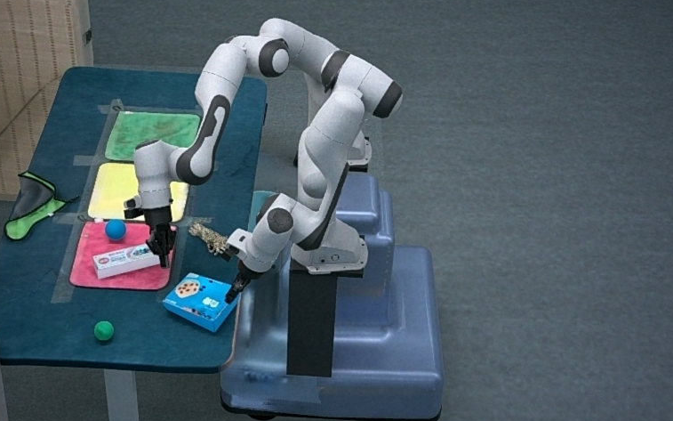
front-most of the spot at x=0, y=127, the spot at x=296, y=220: spot at x=296, y=220
distance from camera to the blue snack box at x=206, y=294 (feet): 11.0
est. distance the blue snack box at x=206, y=294 to the spot at x=318, y=116 (feet): 2.1
